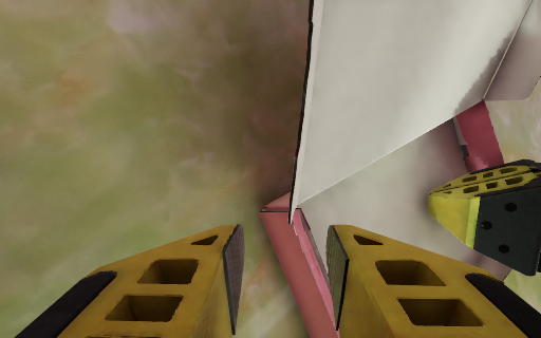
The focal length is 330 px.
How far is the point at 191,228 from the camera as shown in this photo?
15.5 cm

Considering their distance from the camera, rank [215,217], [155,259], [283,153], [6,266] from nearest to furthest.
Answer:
[155,259], [6,266], [215,217], [283,153]

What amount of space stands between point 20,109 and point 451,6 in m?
0.187

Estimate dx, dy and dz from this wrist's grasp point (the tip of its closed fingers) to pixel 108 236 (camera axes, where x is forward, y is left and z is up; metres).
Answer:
(0.040, 0.073, -0.011)

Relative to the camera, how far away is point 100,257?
0.442 ft

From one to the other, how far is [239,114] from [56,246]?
101 millimetres

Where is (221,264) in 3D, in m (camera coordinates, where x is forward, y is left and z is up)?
(0.071, 0.011, -0.021)

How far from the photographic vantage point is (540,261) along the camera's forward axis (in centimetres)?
19.8

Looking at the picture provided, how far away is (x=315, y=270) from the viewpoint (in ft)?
0.500

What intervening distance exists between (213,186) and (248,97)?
5.3 centimetres

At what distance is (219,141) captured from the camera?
16.7 cm

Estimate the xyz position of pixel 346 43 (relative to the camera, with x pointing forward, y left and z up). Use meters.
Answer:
(0.115, -0.027, 0.044)

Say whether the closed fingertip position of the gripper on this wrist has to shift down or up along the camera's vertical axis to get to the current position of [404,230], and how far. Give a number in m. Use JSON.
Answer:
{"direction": "down", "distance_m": 0.026}

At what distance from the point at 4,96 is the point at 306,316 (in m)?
0.169

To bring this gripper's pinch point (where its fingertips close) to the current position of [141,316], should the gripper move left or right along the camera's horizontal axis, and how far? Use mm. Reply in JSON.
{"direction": "left", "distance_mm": 29}

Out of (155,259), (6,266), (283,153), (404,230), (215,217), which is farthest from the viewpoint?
(404,230)

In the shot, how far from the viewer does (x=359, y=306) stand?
0.064 m

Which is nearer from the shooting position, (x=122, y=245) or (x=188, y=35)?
(x=122, y=245)

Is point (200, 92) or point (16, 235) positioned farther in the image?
point (200, 92)

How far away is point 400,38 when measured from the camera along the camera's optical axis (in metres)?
0.135

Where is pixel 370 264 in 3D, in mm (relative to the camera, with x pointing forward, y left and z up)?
(67, -21, -20)

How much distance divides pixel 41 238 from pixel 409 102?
178mm

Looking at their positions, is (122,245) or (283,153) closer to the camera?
(122,245)

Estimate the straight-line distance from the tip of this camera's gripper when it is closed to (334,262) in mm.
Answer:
18

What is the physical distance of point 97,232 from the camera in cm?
13.5

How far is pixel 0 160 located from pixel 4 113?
0.058 ft

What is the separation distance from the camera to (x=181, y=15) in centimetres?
16.4
